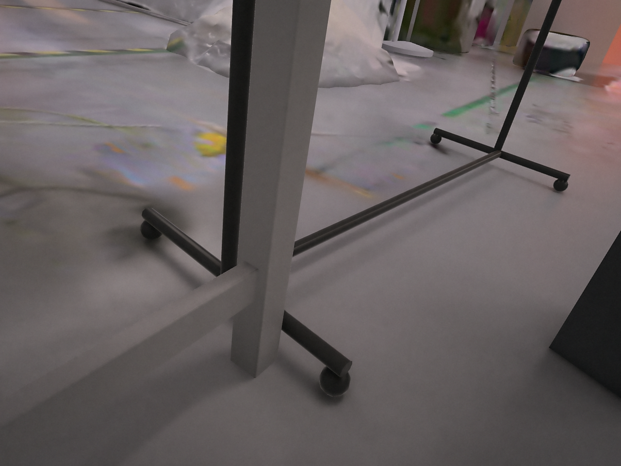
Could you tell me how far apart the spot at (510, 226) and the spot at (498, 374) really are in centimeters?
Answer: 46 cm.
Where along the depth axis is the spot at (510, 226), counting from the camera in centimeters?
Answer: 91 cm.
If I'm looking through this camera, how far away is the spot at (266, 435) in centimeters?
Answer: 42 cm.
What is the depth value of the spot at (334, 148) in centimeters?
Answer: 116 cm.
